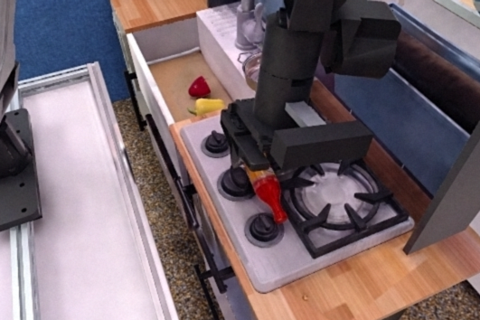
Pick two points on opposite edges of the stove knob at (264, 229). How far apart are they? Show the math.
Physical span: about 3.5 cm
Endpoints: (254, 218), (274, 239)
Span in the image = sqrt((274 - 254)^2 + (239 - 218)^2) = 29 px
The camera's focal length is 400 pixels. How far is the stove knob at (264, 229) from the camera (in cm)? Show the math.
Distance from the camera = focal length * physical span / span in the image = 400 * 3.5 / 29 = 48.3 cm
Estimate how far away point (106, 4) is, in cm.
121.1
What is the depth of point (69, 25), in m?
1.21
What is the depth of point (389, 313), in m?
0.43
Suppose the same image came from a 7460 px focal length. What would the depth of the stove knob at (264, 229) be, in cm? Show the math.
Distance from the camera = focal length * physical span / span in the image = 7460 * 3.5 / 29 = 900.3 cm
